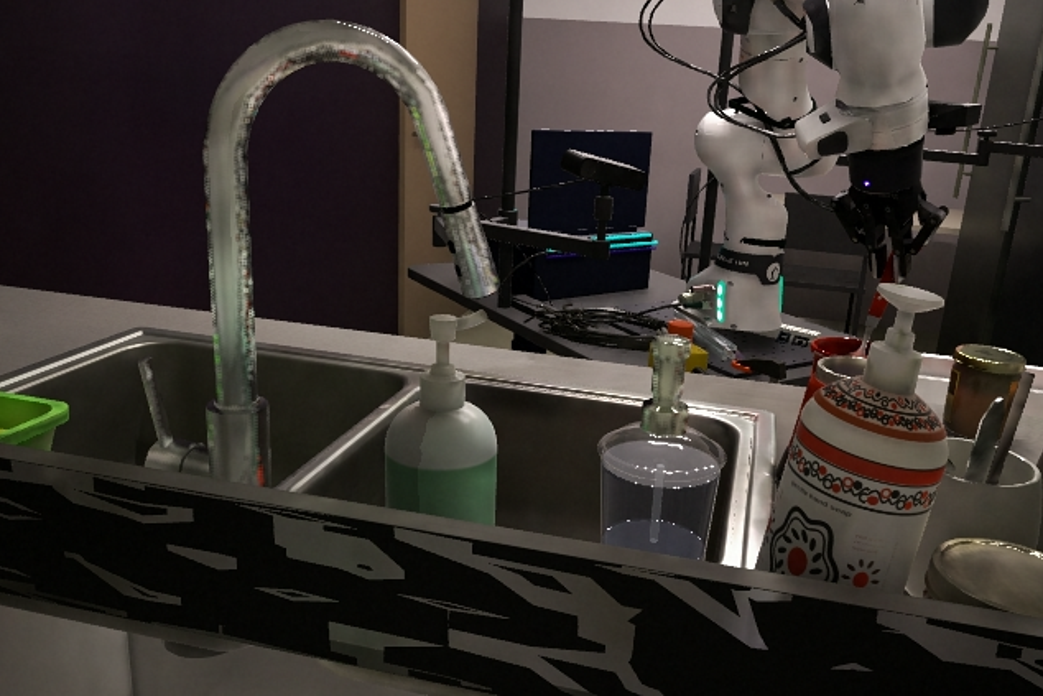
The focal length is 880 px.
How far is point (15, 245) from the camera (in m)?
1.97
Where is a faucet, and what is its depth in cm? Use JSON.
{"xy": [264, 60], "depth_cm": 61.2}
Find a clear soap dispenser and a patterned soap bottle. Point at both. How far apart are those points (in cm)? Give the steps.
Clear soap dispenser: at (653, 487), depth: about 56.4 cm
Patterned soap bottle: at (877, 461), depth: about 48.4 cm
Offset across the image: about 11.9 cm
Depth offset = 56.4 - 48.4 = 8.0 cm
Straight-line distance = sqrt(offset across the image^2 + depth offset^2) = sqrt(11.9^2 + 8.0^2) = 14.3 cm
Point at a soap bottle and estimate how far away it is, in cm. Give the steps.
Location: (461, 448)
Edge pixels: (394, 417), (486, 417)
Apparent size = 486 - 394 = 92 px
Physical size: about 6.4 cm
Distance from the camera = focal length * physical size / apparent size = 880 * 6.4 / 92 = 61.2 cm
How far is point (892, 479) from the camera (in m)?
0.48
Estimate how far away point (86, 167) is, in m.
2.14
